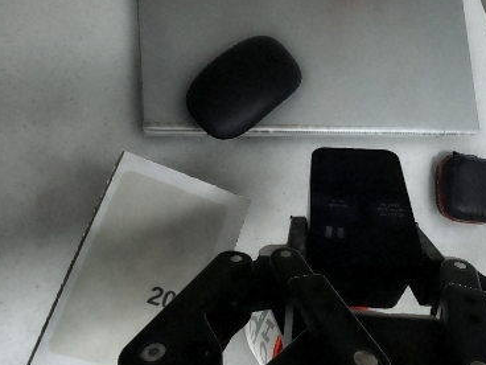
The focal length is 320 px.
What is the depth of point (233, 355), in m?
0.288
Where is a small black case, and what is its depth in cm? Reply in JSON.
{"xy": [480, 180], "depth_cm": 34.5}
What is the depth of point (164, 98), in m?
0.272
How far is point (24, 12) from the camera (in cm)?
26.6
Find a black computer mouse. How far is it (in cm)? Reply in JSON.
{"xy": [244, 86], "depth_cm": 26.0}
